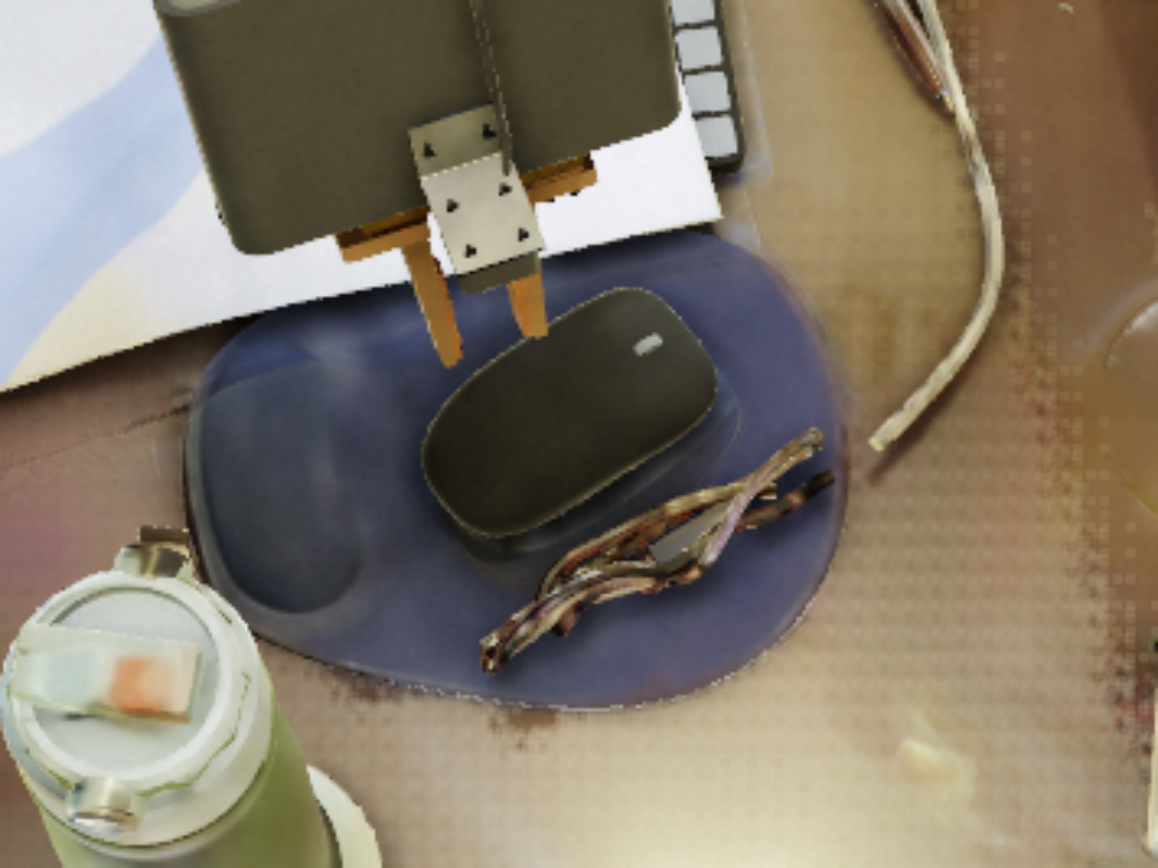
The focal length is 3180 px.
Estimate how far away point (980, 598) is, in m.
1.10
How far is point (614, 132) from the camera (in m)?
0.94
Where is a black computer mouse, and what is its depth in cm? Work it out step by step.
Pixel: (562, 435)
Edge pixels: (435, 495), (691, 331)
Size in the image = √((691 − 435)² + (495 − 331)²) = 304 px
Actual size ≈ 10.9 cm
Depth = focal length × actual size / size in the image = 3180 × 10.9 / 304 = 114.0 cm
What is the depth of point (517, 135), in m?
0.93
